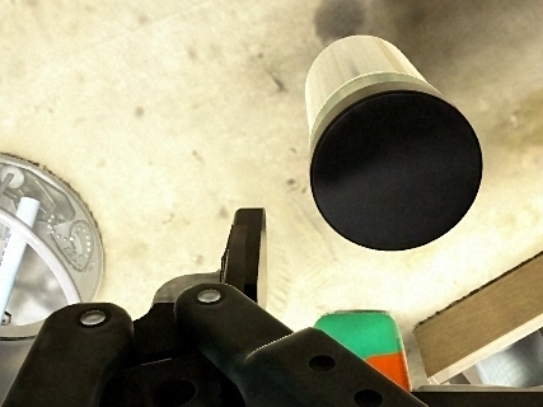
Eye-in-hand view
If I'm looking through this camera, how far away is the spot at (168, 174) in m?
0.312 m
If I'm looking through this camera, how far away is the spot at (237, 263) in m?
0.128 m
If I'm looking through this camera, how far away is the spot at (172, 365) in m?
0.109 m
If I'm looking through this camera, how far away is the spot at (37, 338) in m?
0.104 m
If I'm looking through this camera, how far away is the spot at (345, 312) in m?
0.339 m
If I'm looking through this camera, how far away is the spot at (87, 38) in m?
0.288 m
Looking at this photo, what's the depth of the spot at (401, 201) in m?
0.200 m
Please compute the straight-line distance between the spot at (87, 38) and the spot at (401, 201). Report lengths in m.
0.161 m
